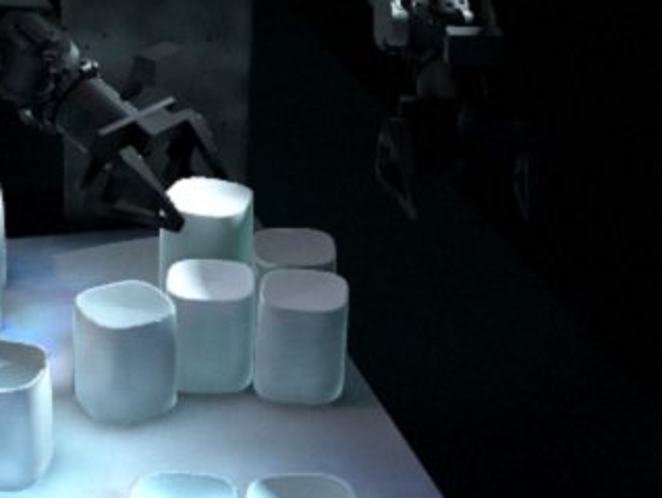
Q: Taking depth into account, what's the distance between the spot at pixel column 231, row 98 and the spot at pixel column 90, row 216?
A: 0.6 ft
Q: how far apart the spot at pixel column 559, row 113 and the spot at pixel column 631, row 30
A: 1.1 ft
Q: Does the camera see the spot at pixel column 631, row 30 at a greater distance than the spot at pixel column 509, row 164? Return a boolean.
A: False
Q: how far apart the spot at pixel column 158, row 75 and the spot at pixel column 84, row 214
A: 1.2 ft
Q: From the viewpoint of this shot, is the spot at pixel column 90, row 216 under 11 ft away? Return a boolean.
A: True
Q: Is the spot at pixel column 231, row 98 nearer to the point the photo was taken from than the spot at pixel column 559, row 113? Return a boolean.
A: True
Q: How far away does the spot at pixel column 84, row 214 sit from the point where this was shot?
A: 5.3 ft
